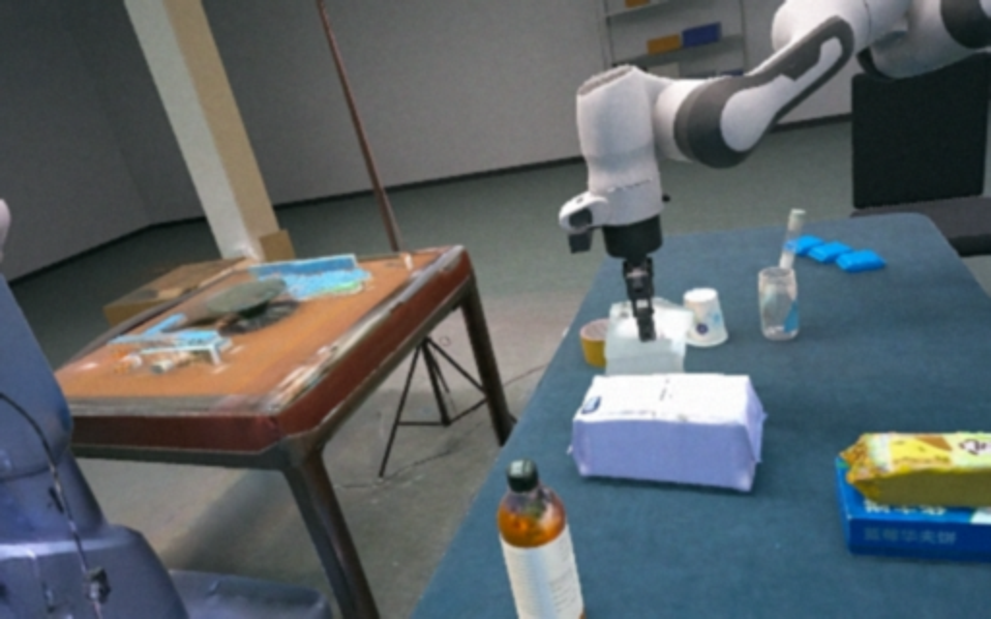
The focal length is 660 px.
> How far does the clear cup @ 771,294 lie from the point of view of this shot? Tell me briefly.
The clear cup @ 771,294 lies at roughly 106.5cm from the camera.
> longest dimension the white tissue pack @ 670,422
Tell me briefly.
The longest visible dimension of the white tissue pack @ 670,422 is 22.3cm.
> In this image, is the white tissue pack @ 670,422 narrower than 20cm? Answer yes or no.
yes
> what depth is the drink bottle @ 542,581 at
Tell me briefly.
From the lens, the drink bottle @ 542,581 is about 60.2cm away.
